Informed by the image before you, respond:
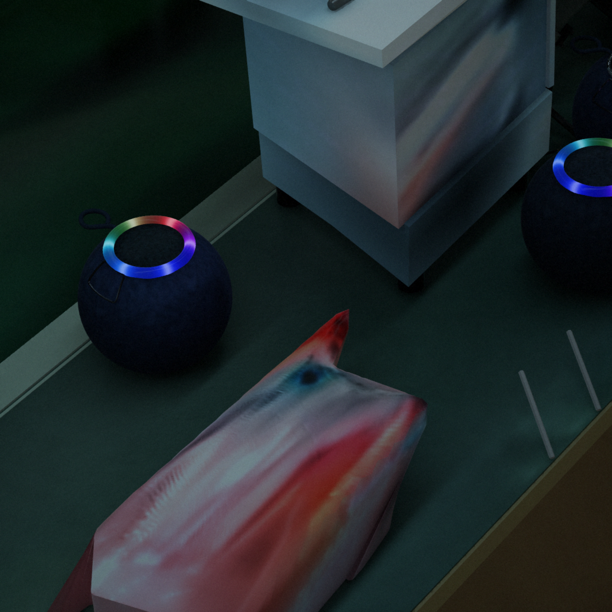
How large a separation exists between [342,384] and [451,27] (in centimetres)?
31.5

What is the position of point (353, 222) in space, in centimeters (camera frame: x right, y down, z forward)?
(4.1, -7.4, 213.3)

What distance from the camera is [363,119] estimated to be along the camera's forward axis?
6.642 ft

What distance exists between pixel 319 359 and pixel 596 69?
1.415 ft

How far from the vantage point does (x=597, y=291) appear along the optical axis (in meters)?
2.10

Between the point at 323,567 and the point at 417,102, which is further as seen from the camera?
the point at 417,102

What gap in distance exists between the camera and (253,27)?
6.877 ft

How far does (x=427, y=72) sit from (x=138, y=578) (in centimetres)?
49.5

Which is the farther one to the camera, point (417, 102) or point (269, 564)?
point (417, 102)

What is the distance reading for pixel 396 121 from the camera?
6.526 ft

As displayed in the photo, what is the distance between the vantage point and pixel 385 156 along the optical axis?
2025 millimetres

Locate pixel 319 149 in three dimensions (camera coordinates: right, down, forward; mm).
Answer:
(12, -135, 2105)

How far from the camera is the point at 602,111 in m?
2.17

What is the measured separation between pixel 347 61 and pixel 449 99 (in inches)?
4.07

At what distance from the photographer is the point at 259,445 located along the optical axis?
1.88 m

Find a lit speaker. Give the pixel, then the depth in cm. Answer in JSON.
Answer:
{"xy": [175, 320], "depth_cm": 200.3}

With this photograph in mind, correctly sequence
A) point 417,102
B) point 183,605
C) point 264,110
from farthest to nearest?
point 264,110 → point 417,102 → point 183,605

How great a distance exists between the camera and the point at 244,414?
6.275 feet
